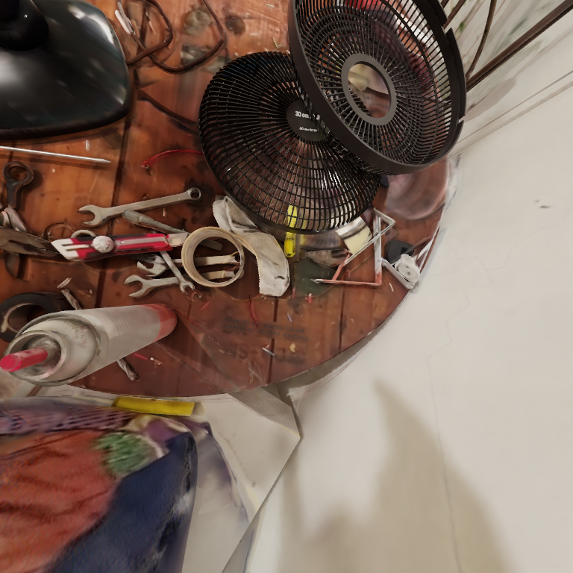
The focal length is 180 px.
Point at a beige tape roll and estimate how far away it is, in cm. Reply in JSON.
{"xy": [204, 232], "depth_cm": 25.5}
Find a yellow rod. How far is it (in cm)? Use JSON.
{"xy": [152, 406], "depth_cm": 30.2}
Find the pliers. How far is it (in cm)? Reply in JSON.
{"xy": [27, 247], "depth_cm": 23.8}
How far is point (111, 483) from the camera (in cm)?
20.5
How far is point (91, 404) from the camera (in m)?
0.279
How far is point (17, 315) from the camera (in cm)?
23.4
